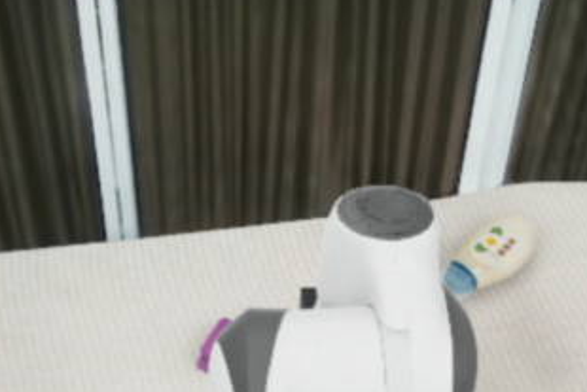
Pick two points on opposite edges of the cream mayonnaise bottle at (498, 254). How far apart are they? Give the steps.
Real size ≈ 7.2 cm
Edges: (478, 229), (512, 272)
Apparent size = √((512 − 478)² + (272 − 229)²) = 55 px
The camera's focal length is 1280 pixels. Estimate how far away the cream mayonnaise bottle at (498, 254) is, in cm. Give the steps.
Depth = focal length × real size ÷ apparent size = 1280 × 7.2 ÷ 55 = 167.6 cm
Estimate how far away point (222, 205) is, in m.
2.08
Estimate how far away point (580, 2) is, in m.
1.98
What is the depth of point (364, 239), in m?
0.88
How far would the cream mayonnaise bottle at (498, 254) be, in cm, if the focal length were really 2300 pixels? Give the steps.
Depth = focal length × real size ÷ apparent size = 2300 × 7.2 ÷ 55 = 301.1 cm
